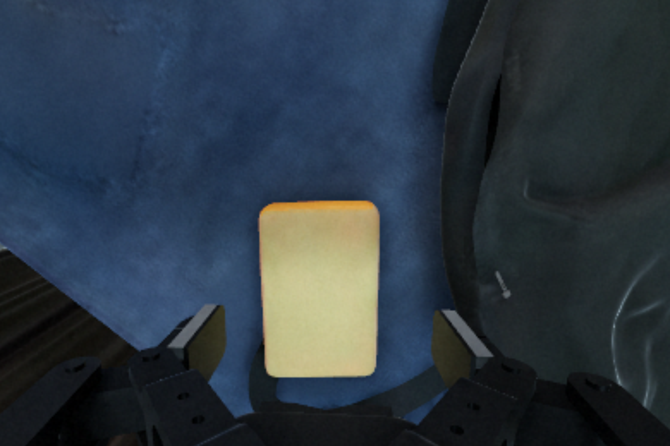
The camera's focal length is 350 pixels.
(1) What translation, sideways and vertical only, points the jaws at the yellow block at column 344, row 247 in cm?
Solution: 1 right / 2 up
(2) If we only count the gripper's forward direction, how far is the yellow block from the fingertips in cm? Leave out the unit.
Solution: 6
